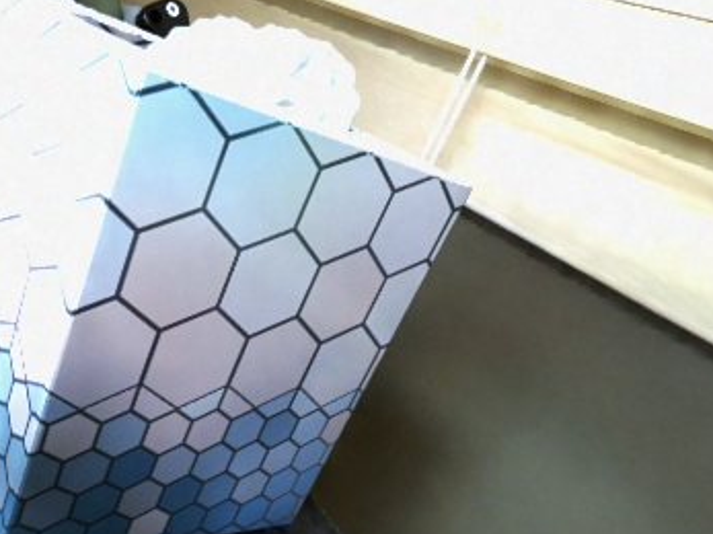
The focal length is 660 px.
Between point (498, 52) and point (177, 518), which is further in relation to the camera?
point (498, 52)

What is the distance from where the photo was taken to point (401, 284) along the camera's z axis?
0.652 ft

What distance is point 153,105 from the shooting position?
0.402 ft

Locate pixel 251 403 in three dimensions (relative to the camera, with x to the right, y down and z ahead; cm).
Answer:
(-2.9, 3.8, 18.1)

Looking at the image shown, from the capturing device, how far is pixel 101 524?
16.4 centimetres

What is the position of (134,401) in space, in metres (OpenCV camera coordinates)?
(-0.054, 0.033, 0.152)

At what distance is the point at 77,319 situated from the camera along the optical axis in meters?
0.131

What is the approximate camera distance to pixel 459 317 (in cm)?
35.6

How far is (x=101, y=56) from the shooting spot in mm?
129

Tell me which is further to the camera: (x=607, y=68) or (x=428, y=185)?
(x=607, y=68)

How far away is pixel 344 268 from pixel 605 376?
17.1 cm

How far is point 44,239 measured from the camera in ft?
0.464

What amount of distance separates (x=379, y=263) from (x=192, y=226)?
6.3cm

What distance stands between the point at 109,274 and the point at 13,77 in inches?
2.60

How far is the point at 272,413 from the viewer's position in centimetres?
18.9

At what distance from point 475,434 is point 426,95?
0.179 m

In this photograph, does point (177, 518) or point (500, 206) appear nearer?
point (177, 518)
